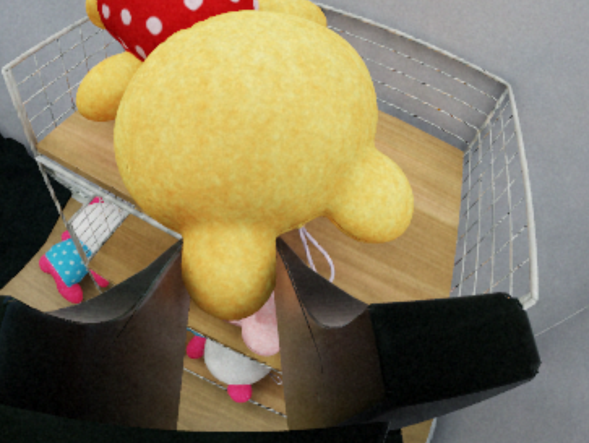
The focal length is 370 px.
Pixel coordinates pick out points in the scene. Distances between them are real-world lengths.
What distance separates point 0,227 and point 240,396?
55.8cm

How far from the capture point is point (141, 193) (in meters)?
0.122

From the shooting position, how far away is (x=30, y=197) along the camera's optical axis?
61.1 cm

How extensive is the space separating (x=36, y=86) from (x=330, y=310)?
63.6 centimetres

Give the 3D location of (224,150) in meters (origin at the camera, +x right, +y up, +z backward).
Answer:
(-0.021, 0.021, -0.108)

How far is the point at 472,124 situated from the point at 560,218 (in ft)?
0.480

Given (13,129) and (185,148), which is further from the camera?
(13,129)

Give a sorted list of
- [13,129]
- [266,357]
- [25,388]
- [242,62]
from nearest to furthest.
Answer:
[25,388] → [242,62] → [266,357] → [13,129]

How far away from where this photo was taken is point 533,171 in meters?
0.296

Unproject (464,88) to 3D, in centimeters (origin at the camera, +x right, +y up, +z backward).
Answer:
(14.2, 10.7, -27.0)

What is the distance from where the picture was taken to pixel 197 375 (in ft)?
1.733

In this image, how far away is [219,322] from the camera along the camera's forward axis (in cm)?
33.7

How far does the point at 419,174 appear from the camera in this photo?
26.9 cm

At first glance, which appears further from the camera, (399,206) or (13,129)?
(13,129)

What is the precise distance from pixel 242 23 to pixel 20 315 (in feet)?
0.376

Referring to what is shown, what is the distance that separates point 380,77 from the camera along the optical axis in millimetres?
294

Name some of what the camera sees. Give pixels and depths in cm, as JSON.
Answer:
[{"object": "yellow stuffed toy", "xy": [214, 138], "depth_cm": 10.7}, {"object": "wooden shelf", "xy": [380, 279], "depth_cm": 20.7}]

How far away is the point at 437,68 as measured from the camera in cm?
26.8
